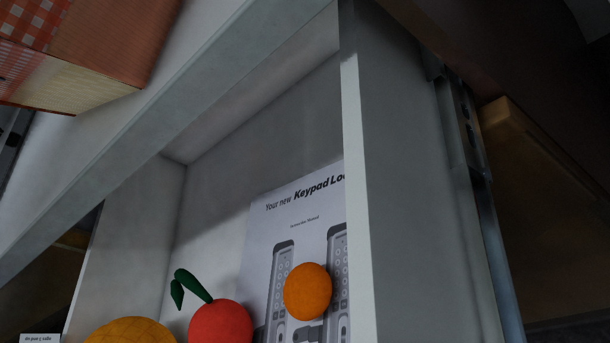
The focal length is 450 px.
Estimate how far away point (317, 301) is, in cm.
30.5
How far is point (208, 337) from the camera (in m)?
0.340
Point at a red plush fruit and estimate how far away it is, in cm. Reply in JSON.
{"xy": [217, 314], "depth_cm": 34.8}
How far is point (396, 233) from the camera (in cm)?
20.7
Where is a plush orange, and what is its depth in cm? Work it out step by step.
Location: (300, 299)
Edge pixels: (307, 262), (307, 320)
Span in pixels = 320 − 262 = 58 px
True span ≈ 4.0 cm
Depth = focal length × true span ÷ span in pixels = 450 × 4.0 ÷ 58 = 31.0 cm
